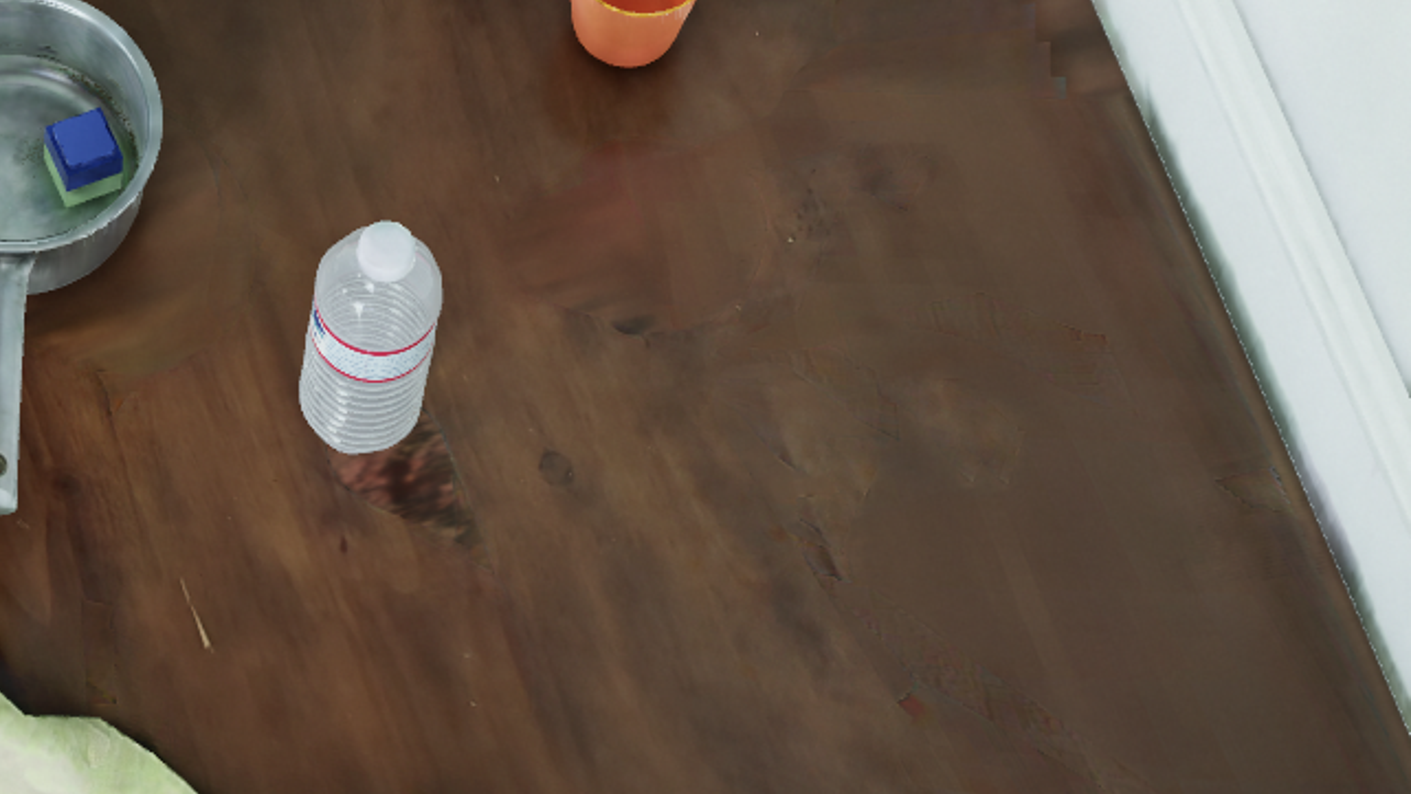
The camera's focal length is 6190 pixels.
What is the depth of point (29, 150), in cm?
329.5
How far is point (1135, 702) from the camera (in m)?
3.189
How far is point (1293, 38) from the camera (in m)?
3.136
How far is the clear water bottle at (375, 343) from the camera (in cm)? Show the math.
Actual size: about 6.5 cm
Edge pixels: (307, 331), (432, 353)
Size in pixels = sqrt((432 - 307)^2 + (353 - 331)^2) = 127 px
Distance = focal length * actual size / size in pixels = 6190 * 6.5 / 127 = 316.8 cm
